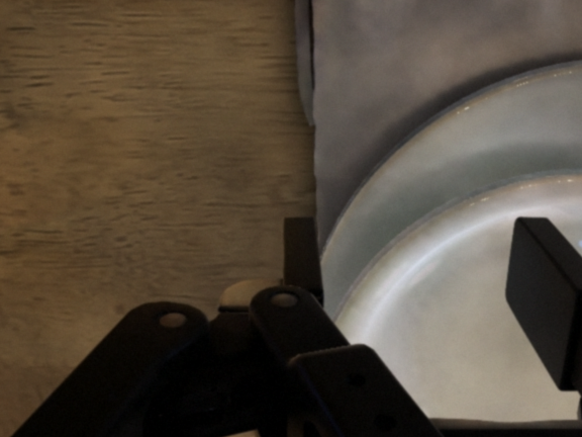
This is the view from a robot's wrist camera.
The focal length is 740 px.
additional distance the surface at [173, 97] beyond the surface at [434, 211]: 3.3 cm.
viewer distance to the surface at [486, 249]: 22.9 cm.
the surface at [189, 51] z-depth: 22.4 cm.
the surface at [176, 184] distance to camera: 24.0 cm.
